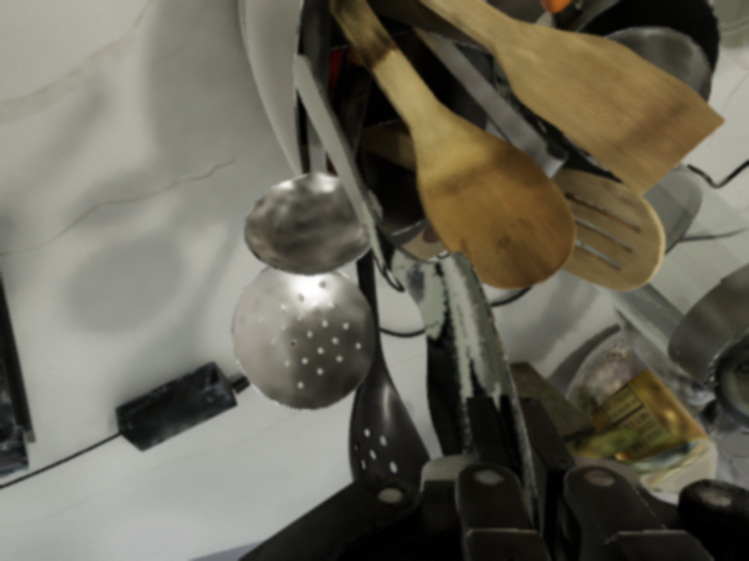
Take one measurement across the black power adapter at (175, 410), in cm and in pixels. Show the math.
True size: about 5.4 cm
Edges: (163, 385), (185, 430)
Size in the image = sqrt((185 - 163)^2 + (430 - 385)^2) = 50 px
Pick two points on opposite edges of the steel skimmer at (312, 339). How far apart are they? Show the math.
True size: about 8.4 cm
Edges: (231, 335), (375, 343)
Size in the image = sqrt((375 - 231)^2 + (343 - 335)^2) = 144 px
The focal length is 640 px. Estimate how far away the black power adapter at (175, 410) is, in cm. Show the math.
Depth = focal length * true size / size in the image = 640 * 5.4 / 50 = 69.1 cm
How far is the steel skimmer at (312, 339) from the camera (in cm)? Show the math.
Depth = focal length * true size / size in the image = 640 * 8.4 / 144 = 37.3 cm
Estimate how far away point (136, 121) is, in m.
0.465
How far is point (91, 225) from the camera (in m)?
0.507
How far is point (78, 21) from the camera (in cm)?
40.7
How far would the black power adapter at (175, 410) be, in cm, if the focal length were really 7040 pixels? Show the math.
Depth = focal length * true size / size in the image = 7040 * 5.4 / 50 = 760.3 cm
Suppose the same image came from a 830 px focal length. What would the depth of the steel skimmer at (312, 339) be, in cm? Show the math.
Depth = focal length * true size / size in the image = 830 * 8.4 / 144 = 48.4 cm
